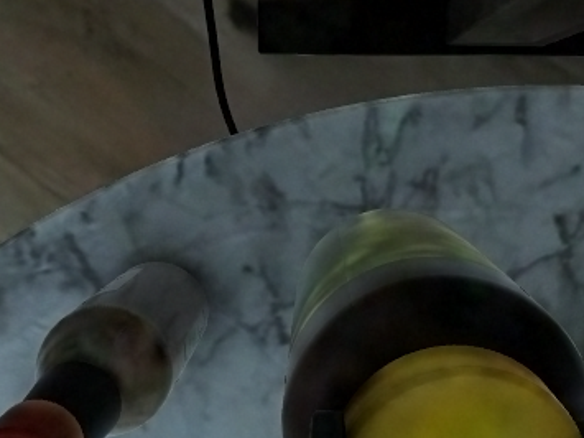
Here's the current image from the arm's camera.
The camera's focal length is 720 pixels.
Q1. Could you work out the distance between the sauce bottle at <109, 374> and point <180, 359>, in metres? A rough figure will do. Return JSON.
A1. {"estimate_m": 0.05}

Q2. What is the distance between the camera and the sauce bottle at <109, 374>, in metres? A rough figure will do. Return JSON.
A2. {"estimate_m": 0.23}

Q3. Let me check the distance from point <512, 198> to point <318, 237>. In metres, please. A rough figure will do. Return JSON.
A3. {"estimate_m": 0.10}

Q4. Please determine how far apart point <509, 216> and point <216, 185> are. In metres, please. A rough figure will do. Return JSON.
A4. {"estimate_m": 0.14}

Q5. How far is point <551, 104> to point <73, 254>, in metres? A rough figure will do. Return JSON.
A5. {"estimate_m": 0.24}

